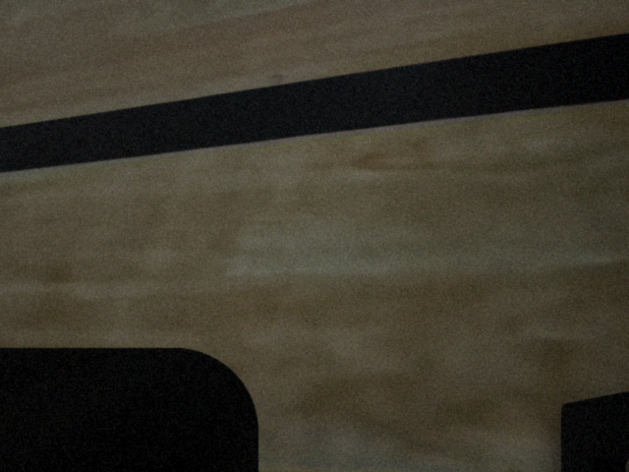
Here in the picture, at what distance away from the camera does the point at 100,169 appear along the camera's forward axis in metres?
0.260

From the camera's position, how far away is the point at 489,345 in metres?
0.145

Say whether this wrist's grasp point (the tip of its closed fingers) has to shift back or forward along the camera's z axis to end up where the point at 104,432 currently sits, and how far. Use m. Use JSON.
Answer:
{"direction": "back", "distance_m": 0.091}

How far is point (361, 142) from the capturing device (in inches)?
8.50

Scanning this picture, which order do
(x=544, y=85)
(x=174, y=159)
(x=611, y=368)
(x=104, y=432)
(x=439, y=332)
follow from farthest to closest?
(x=174, y=159), (x=544, y=85), (x=439, y=332), (x=611, y=368), (x=104, y=432)

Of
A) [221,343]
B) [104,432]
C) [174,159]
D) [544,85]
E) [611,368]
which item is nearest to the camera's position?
[104,432]

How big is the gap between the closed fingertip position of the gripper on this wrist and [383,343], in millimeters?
45

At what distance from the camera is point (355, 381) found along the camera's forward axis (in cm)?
15.0

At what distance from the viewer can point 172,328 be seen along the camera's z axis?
0.601 feet

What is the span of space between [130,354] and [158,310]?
0.510 feet

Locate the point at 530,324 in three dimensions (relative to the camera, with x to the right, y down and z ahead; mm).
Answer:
(56, 23, 145)

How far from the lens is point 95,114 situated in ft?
0.975

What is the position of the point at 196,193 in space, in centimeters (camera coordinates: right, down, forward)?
(-4.6, -1.7, 22.7)

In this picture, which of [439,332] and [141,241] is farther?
[141,241]

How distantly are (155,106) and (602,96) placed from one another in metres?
0.199

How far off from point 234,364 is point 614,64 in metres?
0.167

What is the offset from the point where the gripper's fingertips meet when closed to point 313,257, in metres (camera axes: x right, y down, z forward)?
(-0.001, -0.034, 0.069)

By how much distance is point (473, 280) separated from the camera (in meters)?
0.159

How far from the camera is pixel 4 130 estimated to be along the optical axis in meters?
0.318

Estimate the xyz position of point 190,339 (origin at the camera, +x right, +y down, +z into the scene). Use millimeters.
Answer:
(-38, 32, 178)

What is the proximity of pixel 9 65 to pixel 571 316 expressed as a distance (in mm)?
378

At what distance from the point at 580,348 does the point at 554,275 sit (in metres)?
0.023

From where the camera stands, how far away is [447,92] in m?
0.219

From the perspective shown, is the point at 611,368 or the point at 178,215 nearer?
the point at 611,368

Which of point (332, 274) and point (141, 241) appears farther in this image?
point (141, 241)

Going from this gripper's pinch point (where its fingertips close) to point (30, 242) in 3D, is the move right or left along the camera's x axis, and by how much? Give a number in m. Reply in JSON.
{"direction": "left", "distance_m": 0.116}

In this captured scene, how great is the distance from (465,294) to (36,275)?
0.162 meters
